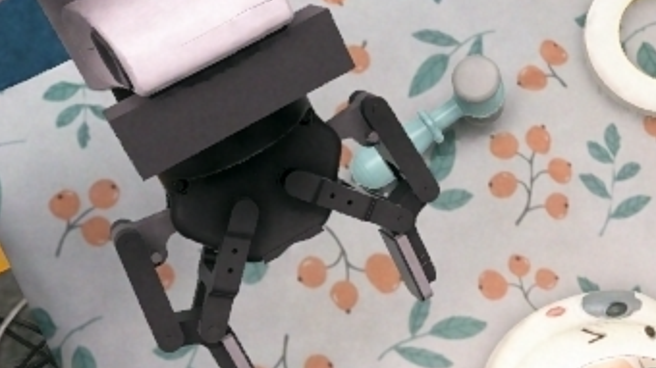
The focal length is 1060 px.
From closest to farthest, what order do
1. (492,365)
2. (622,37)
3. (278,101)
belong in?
(278,101)
(492,365)
(622,37)

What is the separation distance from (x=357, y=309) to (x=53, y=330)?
0.21 metres

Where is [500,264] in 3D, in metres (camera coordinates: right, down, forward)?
(0.124, 0.058, 0.754)

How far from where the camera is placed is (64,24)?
16.78 inches

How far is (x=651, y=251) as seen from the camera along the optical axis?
0.76 meters

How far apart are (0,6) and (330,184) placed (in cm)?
44.8

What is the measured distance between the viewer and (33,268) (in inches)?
29.70

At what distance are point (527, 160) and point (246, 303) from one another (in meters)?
0.23

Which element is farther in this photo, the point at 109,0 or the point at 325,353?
the point at 325,353

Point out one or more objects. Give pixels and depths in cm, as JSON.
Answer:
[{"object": "white tape roll", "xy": [606, 14], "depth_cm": 81.1}, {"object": "light blue toy hammer", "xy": [471, 97], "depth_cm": 72.2}]

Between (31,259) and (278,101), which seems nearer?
(278,101)

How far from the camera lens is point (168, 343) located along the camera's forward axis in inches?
18.77

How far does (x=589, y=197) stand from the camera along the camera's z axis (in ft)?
2.53

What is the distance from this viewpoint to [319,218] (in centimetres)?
48.8

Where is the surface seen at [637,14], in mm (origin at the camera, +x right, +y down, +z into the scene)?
(244, -135, 822)

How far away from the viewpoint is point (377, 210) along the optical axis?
49.5 cm

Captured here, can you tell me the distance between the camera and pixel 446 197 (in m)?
0.77

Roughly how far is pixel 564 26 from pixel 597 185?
134 millimetres
